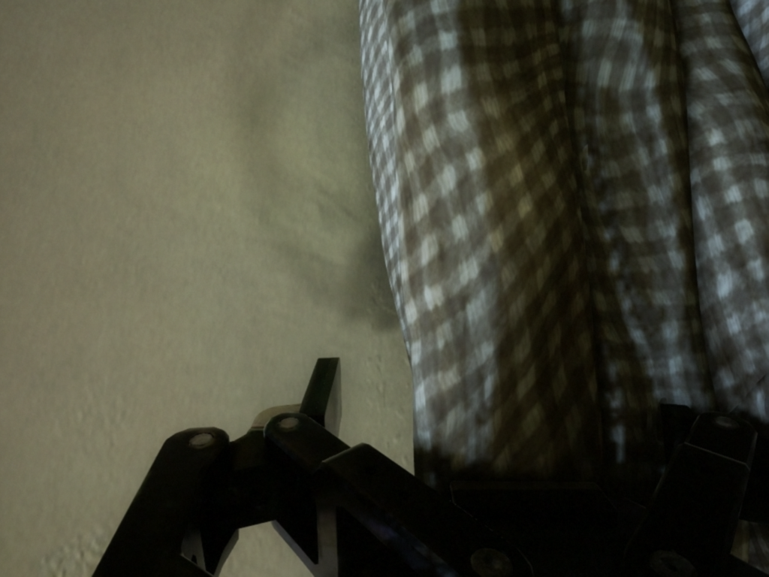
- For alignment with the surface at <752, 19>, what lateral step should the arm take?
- Right 85 mm
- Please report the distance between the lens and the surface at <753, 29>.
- 147 mm
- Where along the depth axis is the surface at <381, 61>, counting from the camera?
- 186 mm
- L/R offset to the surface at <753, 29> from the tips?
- Right 85 mm
